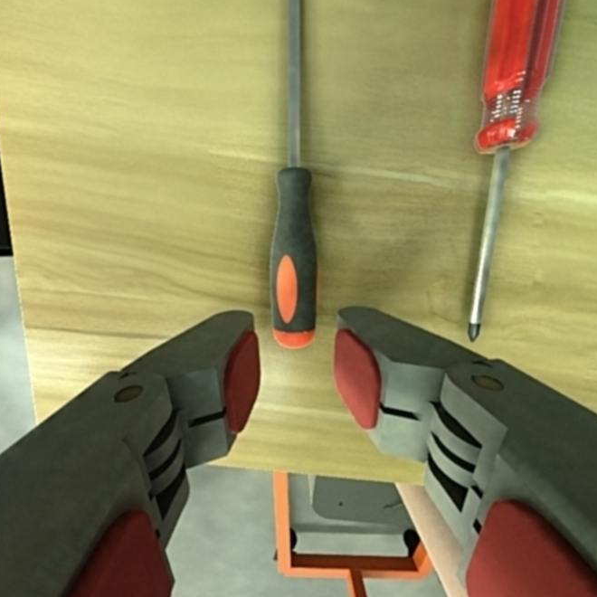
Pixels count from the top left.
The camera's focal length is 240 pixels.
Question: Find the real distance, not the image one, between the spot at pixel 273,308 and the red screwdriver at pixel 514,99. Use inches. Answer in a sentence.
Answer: A string stretched from the spot at pixel 273,308 to the red screwdriver at pixel 514,99 would measure 5.3 in.

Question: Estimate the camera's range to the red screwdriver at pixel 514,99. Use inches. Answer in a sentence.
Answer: The estimated depth of the red screwdriver at pixel 514,99 from the camera is 4.2 in.

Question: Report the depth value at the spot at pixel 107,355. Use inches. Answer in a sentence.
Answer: The scene depth at the spot at pixel 107,355 is 5.4 in.

